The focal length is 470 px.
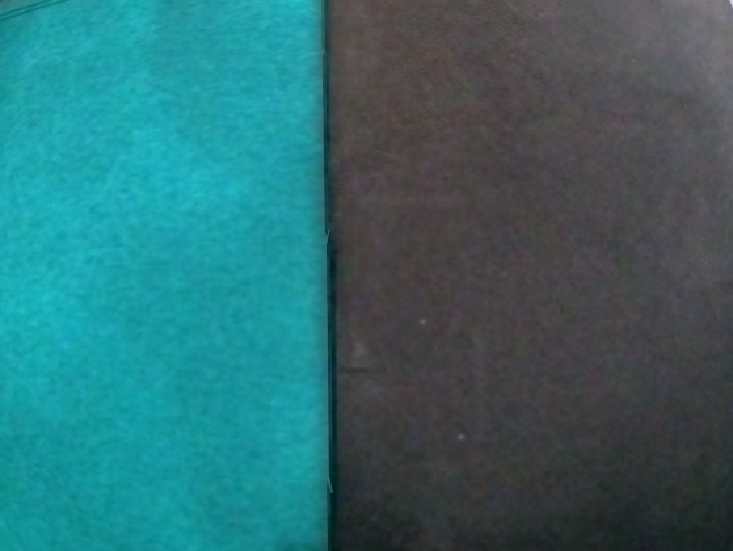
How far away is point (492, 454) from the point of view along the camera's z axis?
141 mm

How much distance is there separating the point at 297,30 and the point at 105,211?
0.319 ft

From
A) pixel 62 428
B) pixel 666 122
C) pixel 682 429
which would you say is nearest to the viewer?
pixel 62 428

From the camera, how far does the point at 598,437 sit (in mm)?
146

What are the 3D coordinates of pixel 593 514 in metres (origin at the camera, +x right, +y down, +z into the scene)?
(0.083, 0.081, 0.139)

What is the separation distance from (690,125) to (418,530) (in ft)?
0.70

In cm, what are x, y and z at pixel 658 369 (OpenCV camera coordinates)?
(11.2, 3.1, 15.3)

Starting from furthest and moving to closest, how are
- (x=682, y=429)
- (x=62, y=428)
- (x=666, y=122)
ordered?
(x=666, y=122) > (x=682, y=429) > (x=62, y=428)

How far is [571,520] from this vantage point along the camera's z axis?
0.14 meters

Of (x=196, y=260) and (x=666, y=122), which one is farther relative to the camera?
(x=666, y=122)

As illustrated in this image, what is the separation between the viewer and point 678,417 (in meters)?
0.15

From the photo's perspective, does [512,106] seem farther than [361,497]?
Yes

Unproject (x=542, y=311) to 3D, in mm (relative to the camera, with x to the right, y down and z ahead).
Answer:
(60, 11, 153)

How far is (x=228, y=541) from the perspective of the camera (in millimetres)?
123

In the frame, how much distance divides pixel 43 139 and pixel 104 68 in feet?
0.12

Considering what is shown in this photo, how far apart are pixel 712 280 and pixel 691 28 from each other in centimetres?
15.2

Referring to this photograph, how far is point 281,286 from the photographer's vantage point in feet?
0.47

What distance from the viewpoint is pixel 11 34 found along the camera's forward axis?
158 millimetres

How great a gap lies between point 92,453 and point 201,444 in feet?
0.12

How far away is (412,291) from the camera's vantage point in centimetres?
15.0

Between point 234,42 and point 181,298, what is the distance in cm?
10.0

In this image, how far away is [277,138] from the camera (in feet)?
0.50

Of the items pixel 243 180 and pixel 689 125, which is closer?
pixel 243 180
